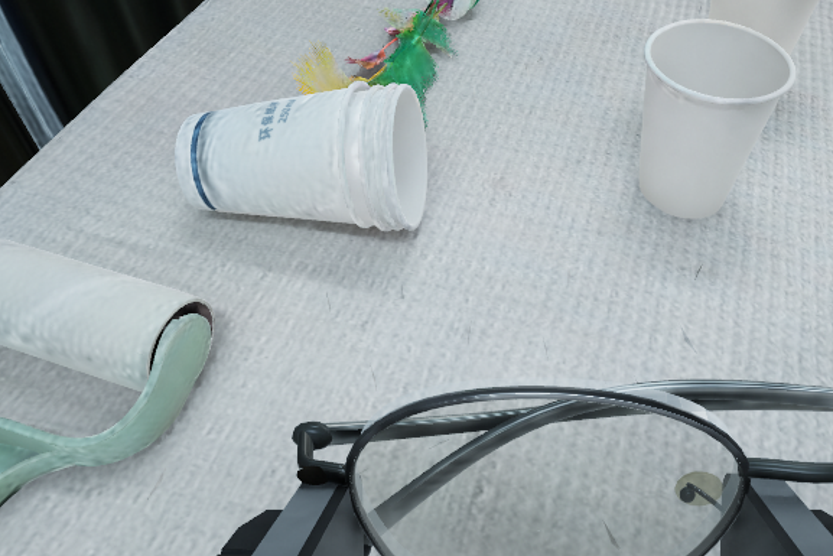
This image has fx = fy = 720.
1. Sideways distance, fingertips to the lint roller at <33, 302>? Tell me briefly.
20 cm left, approximately.
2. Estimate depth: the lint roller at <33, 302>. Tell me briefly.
Roughly 29 cm.
